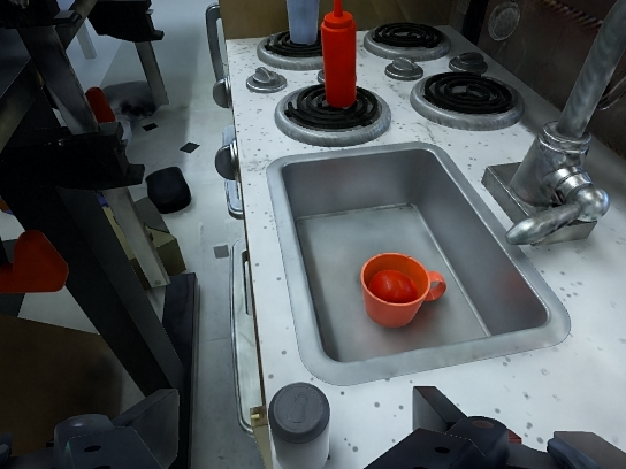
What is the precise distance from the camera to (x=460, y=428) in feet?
0.291

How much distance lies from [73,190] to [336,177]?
0.284m

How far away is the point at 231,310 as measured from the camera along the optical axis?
444mm

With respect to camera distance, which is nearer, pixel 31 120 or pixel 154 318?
pixel 31 120

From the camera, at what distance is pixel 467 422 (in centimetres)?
9.2

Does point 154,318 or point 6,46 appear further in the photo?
point 154,318

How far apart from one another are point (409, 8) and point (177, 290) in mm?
745

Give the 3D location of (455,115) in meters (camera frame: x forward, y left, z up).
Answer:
(0.455, -0.158, 0.132)

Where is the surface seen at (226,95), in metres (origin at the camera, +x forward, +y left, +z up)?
(0.643, 0.134, 0.214)

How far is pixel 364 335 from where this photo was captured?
34.3 cm

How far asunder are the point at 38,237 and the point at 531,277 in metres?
0.379

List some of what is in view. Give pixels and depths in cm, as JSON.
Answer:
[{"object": "faucet handle", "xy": [582, 195], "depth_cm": 28.9}, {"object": "dark gray cylinder", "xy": [298, 402], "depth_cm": 18.0}, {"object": "sink basin", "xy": [478, 269], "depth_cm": 35.2}, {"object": "red bottle", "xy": [336, 46], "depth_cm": 40.4}, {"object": "orange cup", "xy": [397, 261], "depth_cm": 35.8}]

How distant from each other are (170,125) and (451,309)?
1490 mm

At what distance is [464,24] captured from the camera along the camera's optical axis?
0.669 m

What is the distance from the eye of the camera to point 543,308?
0.915 feet

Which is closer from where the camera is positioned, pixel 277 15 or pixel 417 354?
pixel 417 354

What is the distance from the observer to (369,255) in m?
0.409

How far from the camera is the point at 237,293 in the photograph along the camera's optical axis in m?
0.456
